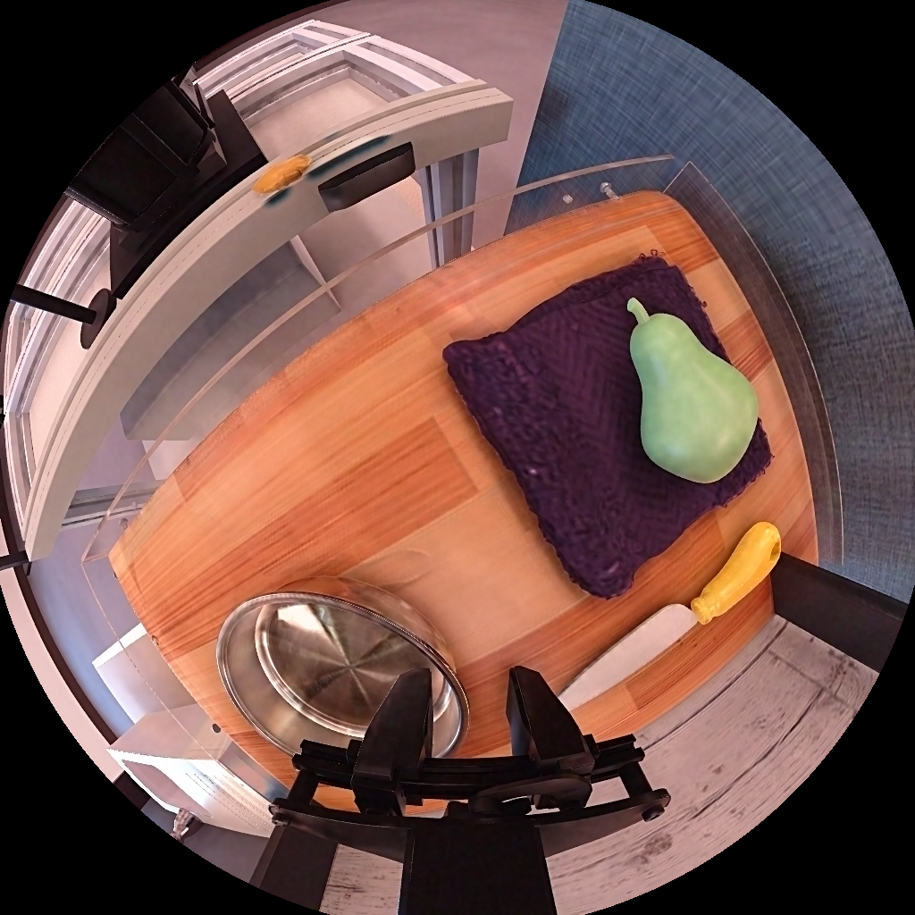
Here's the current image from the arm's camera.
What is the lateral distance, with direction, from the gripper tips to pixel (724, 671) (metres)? right: 0.146
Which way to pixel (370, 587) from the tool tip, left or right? left
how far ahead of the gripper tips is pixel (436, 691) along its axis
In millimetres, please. 10
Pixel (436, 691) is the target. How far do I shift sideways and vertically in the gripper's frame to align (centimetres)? left: 1.3, down: 1.2
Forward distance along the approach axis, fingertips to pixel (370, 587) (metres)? 0.005
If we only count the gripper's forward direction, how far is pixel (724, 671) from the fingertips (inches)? 0.4
